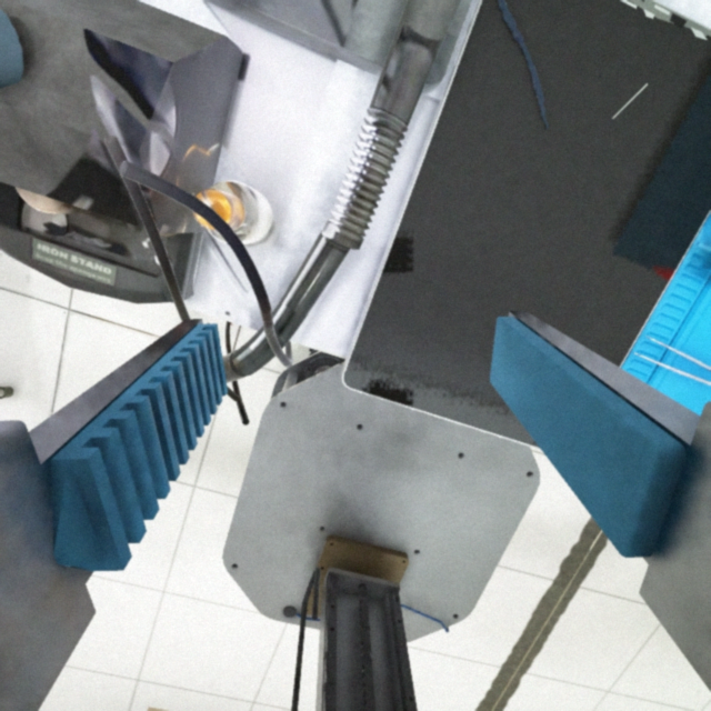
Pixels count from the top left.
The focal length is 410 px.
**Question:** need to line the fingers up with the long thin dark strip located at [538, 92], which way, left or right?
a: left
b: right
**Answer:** b

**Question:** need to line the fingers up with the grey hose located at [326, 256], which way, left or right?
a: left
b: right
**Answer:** a

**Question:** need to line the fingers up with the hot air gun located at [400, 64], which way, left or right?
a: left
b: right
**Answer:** b

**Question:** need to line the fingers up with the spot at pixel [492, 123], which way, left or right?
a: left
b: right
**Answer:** b

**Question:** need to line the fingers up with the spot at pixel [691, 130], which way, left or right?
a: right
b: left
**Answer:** a

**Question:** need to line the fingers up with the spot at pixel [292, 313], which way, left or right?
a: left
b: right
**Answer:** a

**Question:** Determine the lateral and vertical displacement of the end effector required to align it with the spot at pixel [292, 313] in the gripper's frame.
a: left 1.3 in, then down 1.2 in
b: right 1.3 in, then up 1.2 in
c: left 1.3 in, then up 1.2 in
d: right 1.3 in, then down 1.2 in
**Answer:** a

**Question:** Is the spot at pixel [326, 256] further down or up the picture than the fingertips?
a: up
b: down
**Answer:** a

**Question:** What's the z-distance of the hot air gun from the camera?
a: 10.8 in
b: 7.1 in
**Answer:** b

